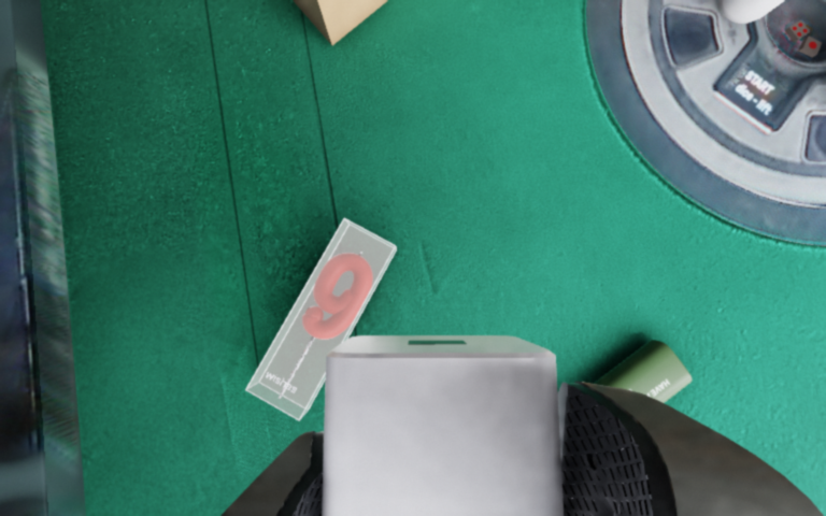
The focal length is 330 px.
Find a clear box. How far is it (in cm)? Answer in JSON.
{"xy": [317, 315], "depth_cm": 15.0}
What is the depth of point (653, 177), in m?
0.171
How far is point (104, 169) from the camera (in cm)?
17.0
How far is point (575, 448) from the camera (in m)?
0.061
